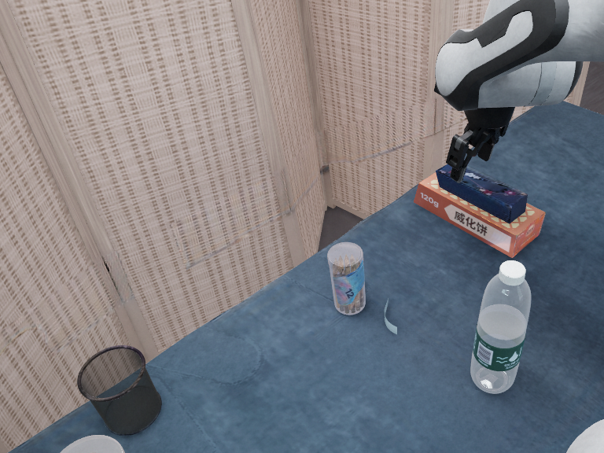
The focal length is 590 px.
Need depth of the clear plastic jar at <351, 293> from the camera. Round it.
Answer: 0.9 m.
Which is farther out, pixel <39, 287> or the dark blue box at <502, 201>?
Answer: Farther: pixel <39, 287>
Estimate the camera's range to pixel <395, 39>. Round it.
Answer: About 1.7 m from the camera.
